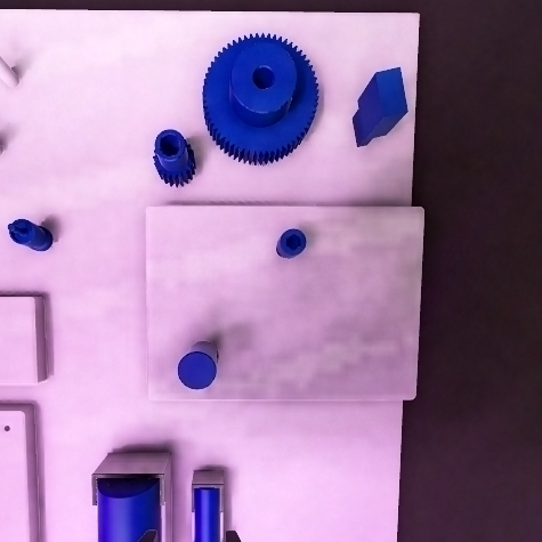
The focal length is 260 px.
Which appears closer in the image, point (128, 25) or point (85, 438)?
point (85, 438)

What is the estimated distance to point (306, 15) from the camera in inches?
7.40

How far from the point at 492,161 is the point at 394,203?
69mm

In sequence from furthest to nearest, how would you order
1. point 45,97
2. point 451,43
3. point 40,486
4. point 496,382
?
point 451,43, point 496,382, point 45,97, point 40,486

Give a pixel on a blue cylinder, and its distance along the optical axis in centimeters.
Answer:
(199, 356), 9.5 centimeters

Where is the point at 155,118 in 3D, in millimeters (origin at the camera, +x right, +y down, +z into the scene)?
(-70, -83, 160)

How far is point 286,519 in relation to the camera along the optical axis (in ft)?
0.436

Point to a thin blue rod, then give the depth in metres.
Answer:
[204, 515], 0.111 metres

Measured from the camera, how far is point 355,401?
15.5 cm

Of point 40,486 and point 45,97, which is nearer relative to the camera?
point 40,486

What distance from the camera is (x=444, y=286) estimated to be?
18.6 cm

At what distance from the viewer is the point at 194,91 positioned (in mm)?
167

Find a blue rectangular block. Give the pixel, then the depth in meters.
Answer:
(382,100), 0.157 meters

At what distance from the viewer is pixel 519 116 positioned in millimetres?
213

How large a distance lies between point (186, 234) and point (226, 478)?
147mm

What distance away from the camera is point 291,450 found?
5.57 inches

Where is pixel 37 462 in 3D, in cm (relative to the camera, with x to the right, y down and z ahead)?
(-14.1, 11.5, 10.6)

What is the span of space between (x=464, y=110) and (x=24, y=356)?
297mm

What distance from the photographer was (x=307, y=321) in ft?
0.471

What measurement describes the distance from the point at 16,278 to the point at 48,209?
0.045 meters
